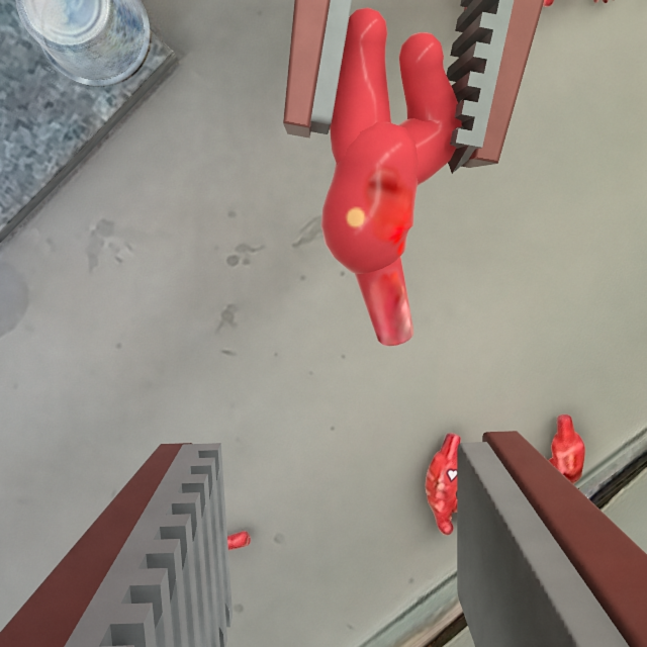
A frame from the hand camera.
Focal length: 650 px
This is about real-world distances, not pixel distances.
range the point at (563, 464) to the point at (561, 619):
0.271 meters
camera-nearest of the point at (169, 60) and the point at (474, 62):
the point at (474, 62)
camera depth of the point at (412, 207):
0.099 meters
